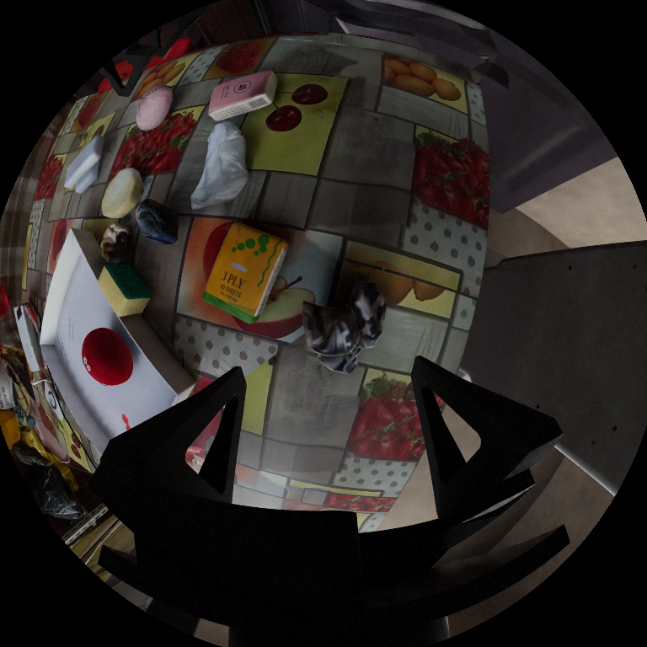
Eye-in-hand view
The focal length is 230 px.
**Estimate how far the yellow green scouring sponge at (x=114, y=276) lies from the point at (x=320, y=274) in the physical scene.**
8.4 inches

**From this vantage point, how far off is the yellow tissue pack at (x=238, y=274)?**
7.1 inches

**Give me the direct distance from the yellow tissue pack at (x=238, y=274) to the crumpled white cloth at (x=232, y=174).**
4.0 inches

